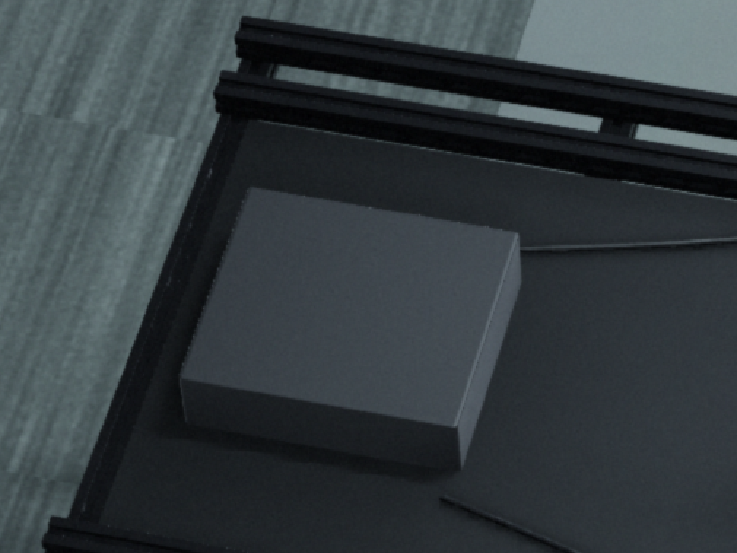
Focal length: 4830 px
measured depth of the spot at column 546, row 118 ... 5.58m
the spot at column 200, row 540 depth value ... 4.32m
camera depth of the spot at column 588, row 296 ... 4.46m
